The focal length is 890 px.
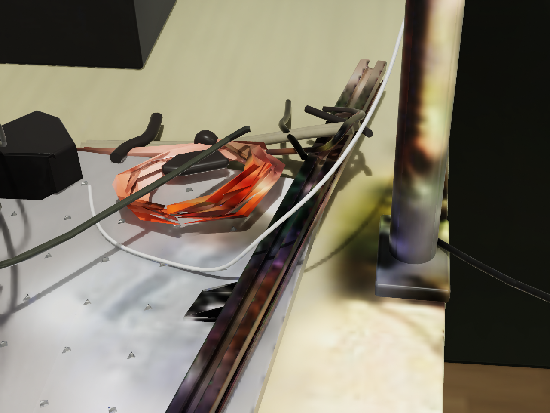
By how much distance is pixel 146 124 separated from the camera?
745mm

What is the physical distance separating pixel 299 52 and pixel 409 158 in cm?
32.4

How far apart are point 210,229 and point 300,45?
0.288m

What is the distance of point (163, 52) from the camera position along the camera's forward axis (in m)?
0.840

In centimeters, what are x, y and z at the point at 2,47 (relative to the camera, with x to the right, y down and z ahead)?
(-25.1, -14.7, 82.0)

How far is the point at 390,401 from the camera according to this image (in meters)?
0.511

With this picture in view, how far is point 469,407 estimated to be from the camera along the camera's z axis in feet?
5.102

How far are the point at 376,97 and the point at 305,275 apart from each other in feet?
0.421

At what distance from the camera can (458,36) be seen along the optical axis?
0.486m

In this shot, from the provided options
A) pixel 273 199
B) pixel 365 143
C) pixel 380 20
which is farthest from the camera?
pixel 380 20

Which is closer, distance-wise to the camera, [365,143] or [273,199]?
[273,199]

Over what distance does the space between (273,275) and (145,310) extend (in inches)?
3.34

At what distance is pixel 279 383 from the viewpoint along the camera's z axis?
524 millimetres

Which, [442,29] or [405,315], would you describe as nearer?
[442,29]

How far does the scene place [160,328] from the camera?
0.547 metres

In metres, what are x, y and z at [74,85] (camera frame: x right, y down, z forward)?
(-0.180, -0.108, 0.797)

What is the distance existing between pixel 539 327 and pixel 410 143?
4.132 ft

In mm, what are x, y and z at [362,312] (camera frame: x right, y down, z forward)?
(55, 67, 567)

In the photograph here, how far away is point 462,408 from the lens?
1.554 m

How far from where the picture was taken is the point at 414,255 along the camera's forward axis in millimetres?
581

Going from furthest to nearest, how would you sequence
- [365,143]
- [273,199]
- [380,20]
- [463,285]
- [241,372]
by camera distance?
[463,285] > [380,20] > [365,143] > [273,199] > [241,372]

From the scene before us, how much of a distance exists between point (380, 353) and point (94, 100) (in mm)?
372

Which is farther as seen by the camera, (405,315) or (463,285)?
(463,285)
